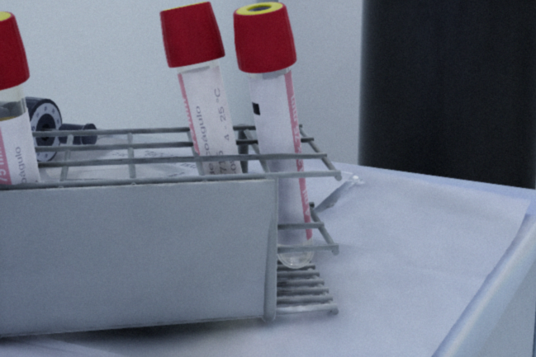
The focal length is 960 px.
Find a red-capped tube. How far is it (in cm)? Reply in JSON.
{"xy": [199, 44], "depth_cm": 26.8}
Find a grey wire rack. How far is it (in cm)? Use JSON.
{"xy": [233, 261], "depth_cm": 25.5}
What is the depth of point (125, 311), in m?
0.252
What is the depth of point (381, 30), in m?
0.645
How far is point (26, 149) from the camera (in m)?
0.242
